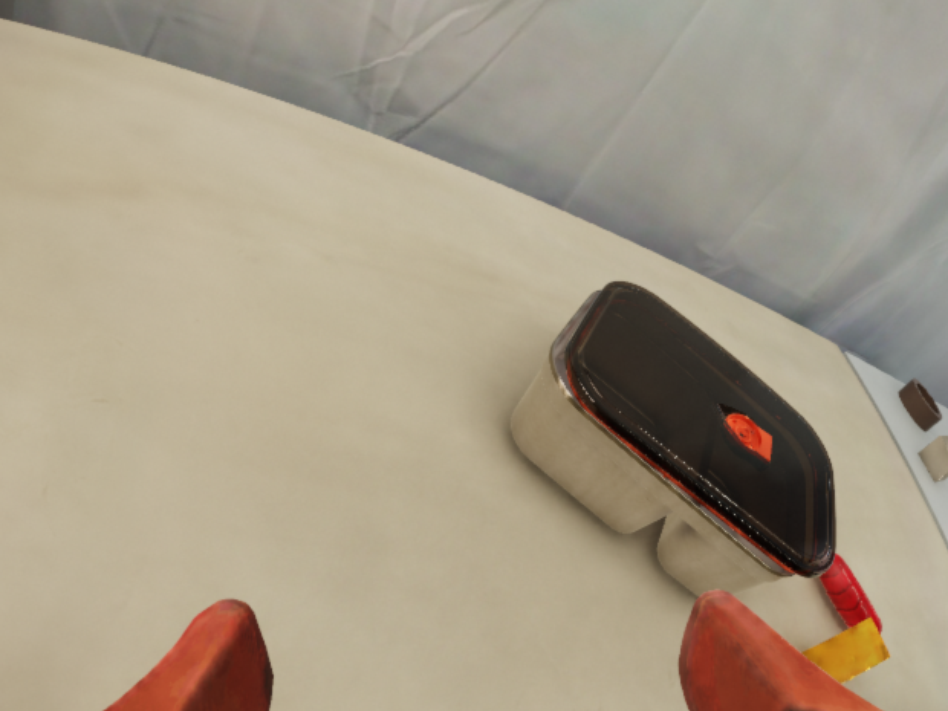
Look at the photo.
| the spot at (383, 499)/the dark lid near (612, 375) closer to jaws | the spot at (383, 499) |
| the spot at (31, 370) lateral offset from jaws | 21 centimeters left |
| remaining stroke from the fingertips to the spot at (31, 370) | 14 centimeters |
